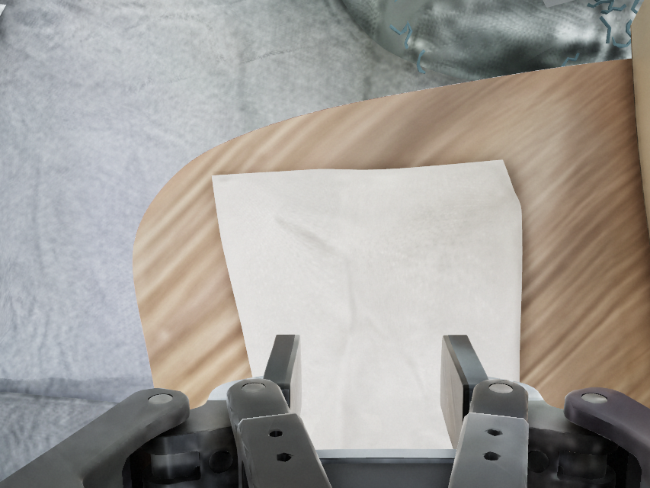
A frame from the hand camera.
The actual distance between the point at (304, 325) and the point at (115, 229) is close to 55 cm.
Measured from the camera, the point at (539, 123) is 34 cm away.
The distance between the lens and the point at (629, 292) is 32 cm.
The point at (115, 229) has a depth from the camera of 82 cm.
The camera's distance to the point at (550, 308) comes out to 32 cm.
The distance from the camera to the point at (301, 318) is 32 cm.
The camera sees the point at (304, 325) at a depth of 32 cm.
